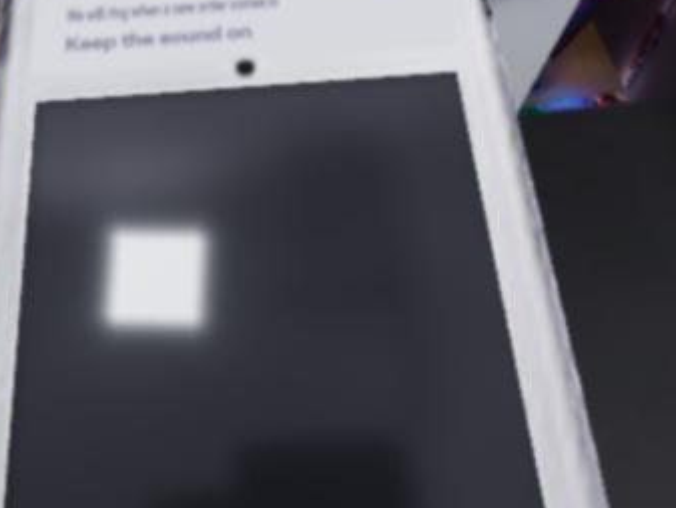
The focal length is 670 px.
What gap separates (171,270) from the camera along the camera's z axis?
0.086 metres

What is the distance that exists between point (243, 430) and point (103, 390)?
1.8cm

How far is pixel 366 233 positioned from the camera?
90 mm

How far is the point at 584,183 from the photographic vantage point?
23.1 centimetres

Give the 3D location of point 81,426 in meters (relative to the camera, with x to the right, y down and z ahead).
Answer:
(-0.031, 0.021, 0.077)

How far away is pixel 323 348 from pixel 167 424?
0.021 m

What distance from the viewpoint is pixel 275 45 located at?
0.330 feet

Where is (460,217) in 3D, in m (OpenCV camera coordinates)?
(0.015, -0.005, 0.092)

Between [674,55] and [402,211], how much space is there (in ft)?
0.995

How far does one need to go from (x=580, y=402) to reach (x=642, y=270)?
0.145 m

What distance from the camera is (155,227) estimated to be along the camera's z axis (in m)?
0.088

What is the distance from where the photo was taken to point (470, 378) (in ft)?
0.275

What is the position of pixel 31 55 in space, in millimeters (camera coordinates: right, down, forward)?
(-47, -30, 97)

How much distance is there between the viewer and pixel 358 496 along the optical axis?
0.254ft

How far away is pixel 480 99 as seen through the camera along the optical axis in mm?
99

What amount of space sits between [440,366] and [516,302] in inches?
0.52

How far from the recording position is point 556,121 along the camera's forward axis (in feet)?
0.799
